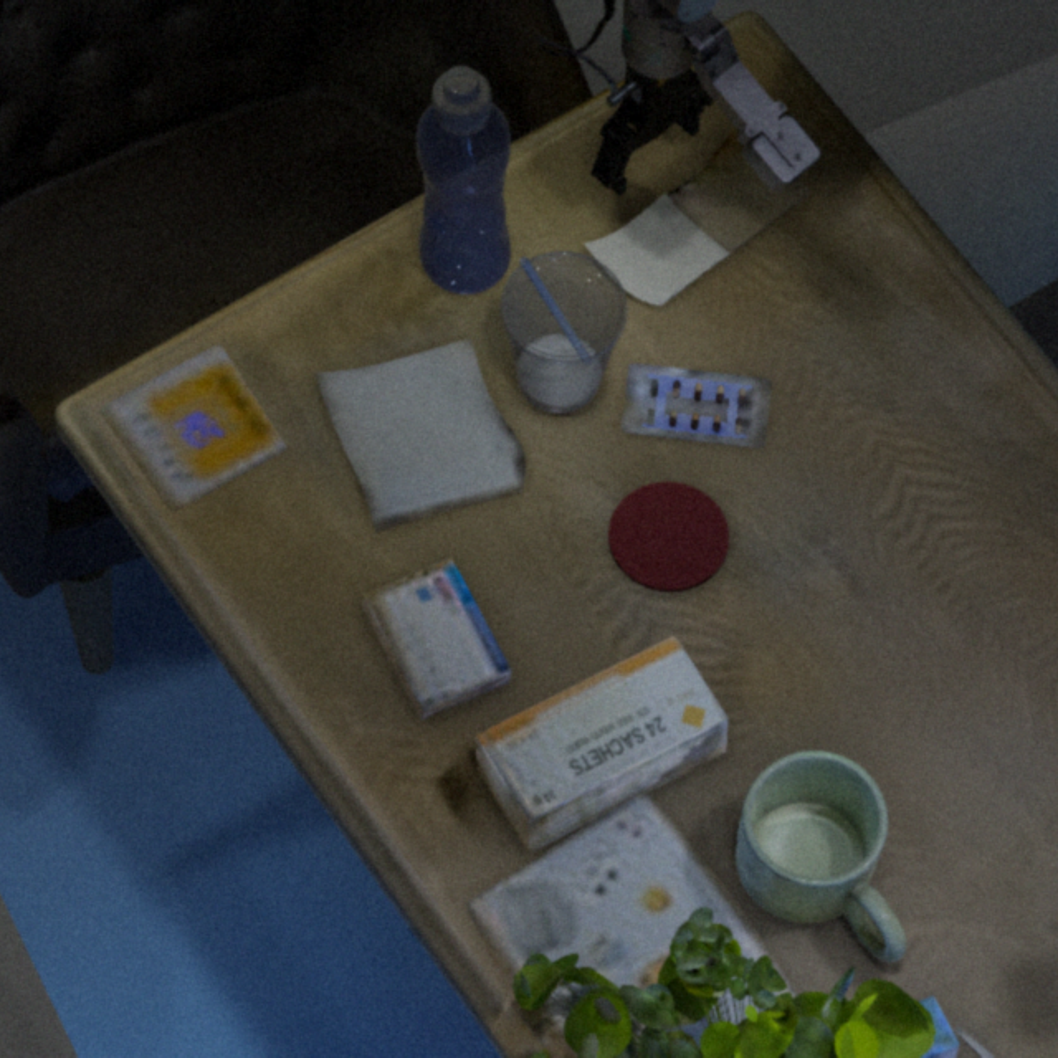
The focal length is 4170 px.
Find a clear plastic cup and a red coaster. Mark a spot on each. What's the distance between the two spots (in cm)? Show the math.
Clear plastic cup: at (577, 384), depth ≈ 304.6 cm
Red coaster: at (665, 539), depth ≈ 305.2 cm
Difference in the image plane ≈ 13.0 cm
Depth difference = 305.2 − 304.6 = 0.6 cm
Total distance = √(difference in the image plane² + depth difference²) = √(13.0² + 0.6²) = 13.0 cm
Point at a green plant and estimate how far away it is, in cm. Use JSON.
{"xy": [698, 953], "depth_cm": 271.2}
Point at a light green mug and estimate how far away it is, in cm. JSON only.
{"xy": [812, 829], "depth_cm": 295.0}
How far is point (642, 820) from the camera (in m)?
2.95
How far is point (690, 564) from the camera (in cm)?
304.4
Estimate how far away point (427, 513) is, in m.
3.05
